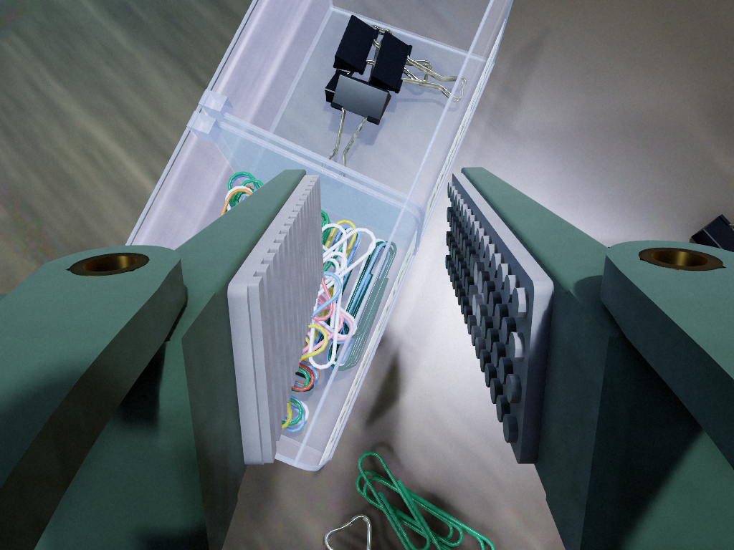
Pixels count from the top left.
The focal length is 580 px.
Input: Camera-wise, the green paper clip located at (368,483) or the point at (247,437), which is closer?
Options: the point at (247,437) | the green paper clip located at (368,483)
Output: the point at (247,437)
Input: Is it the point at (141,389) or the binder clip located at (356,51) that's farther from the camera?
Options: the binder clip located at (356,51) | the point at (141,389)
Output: the binder clip located at (356,51)
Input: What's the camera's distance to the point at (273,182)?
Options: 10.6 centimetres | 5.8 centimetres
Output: 10.6 centimetres
